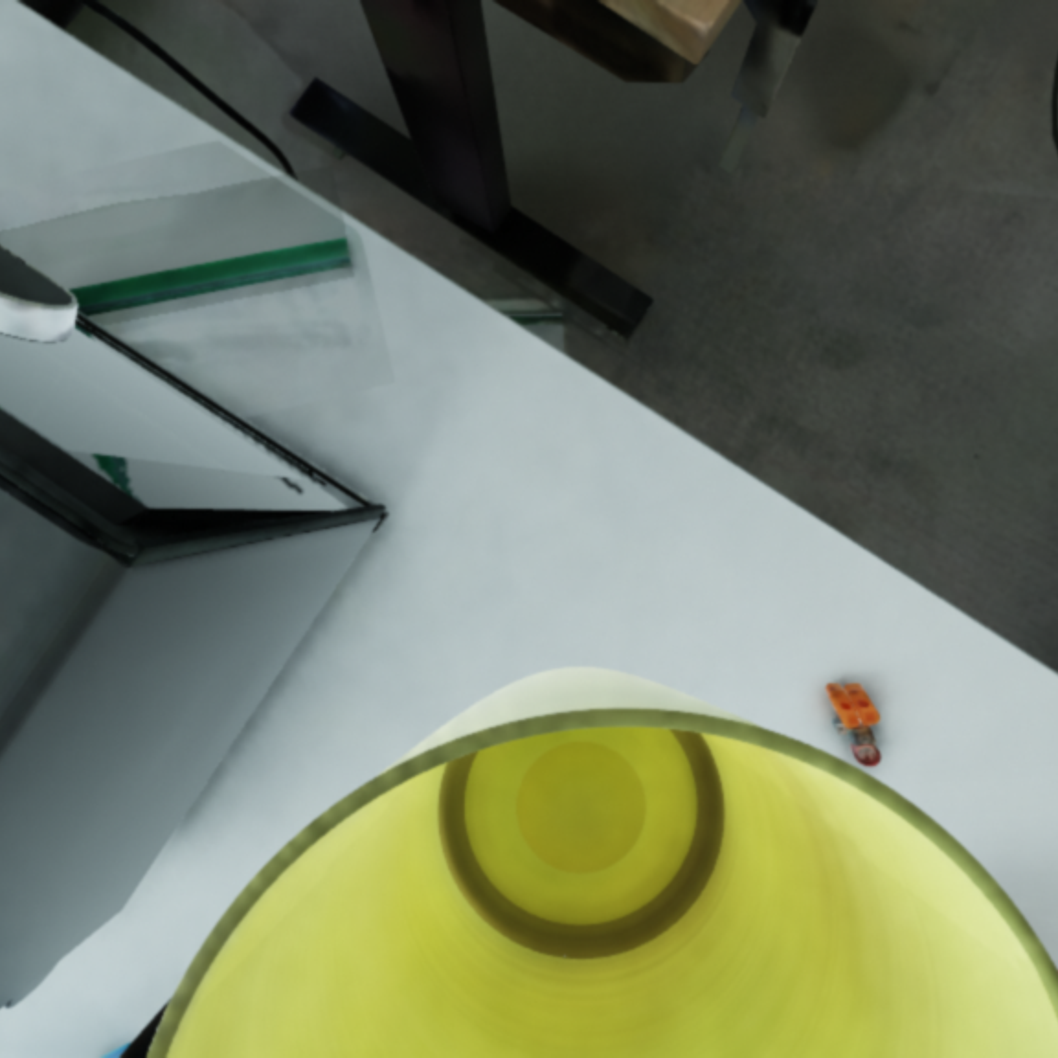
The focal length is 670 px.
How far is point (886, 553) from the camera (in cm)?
110.2
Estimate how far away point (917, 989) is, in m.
0.08
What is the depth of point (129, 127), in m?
0.36
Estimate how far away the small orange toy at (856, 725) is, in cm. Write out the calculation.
True size ≈ 4.1 cm
Edges: (849, 683), (863, 765)
Size in the image = sqrt((863 - 849)^2 + (765 - 683)^2) = 83 px
Distance = focal length * true size / size in the image = 670 * 4.1 / 83 = 33.1 cm
